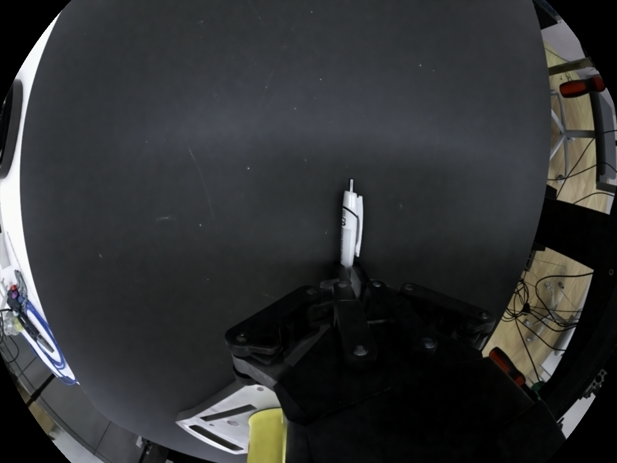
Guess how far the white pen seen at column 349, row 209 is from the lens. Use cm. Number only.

14.9

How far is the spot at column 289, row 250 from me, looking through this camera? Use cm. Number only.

16.8

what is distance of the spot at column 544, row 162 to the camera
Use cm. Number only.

15.8

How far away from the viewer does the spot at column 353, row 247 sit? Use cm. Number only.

15.6

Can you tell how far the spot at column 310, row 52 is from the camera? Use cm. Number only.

13.0

